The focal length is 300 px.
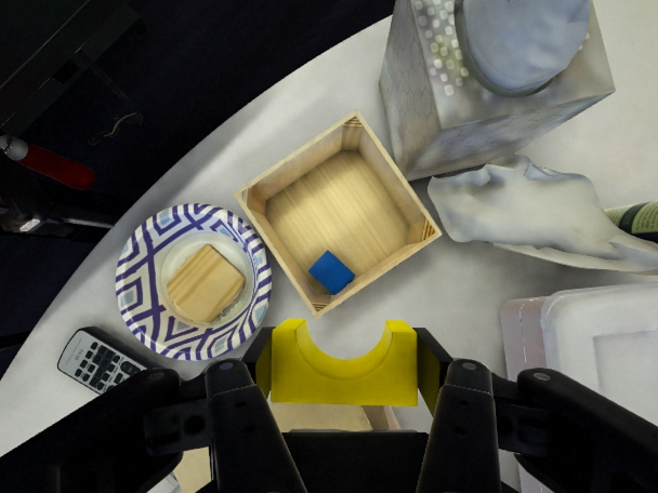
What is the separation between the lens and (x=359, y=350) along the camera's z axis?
0.318 m

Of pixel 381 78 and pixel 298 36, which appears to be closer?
pixel 381 78

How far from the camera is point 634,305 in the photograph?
192 millimetres

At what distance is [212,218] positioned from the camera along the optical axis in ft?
0.975

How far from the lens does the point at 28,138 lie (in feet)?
3.713

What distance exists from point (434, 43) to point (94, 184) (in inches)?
51.41

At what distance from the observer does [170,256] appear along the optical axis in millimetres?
325

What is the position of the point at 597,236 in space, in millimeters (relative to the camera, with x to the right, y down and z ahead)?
(213, -8, 237)

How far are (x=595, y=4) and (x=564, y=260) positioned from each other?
0.983 feet

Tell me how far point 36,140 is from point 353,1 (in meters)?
1.265

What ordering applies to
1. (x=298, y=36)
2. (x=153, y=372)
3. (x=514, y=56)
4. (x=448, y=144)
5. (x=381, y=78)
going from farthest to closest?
(x=298, y=36) > (x=381, y=78) > (x=448, y=144) > (x=514, y=56) > (x=153, y=372)

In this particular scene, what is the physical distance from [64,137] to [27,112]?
11.2cm

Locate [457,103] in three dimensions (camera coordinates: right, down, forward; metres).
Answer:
(0.081, -0.091, 0.191)

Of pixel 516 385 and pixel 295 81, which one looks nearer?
pixel 516 385

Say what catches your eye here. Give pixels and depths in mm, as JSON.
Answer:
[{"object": "crumpled white cloth", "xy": [569, 225], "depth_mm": 243}, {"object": "yellow block", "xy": [294, 378], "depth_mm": 124}, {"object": "flat wooden block", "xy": [220, 285], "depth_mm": 316}, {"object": "patterned paper plate", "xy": [189, 229], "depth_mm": 318}, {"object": "small wooden box", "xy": [314, 195], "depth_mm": 323}]

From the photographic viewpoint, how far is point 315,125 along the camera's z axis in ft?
1.079

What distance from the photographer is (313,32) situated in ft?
3.625

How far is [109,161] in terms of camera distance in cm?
111.7
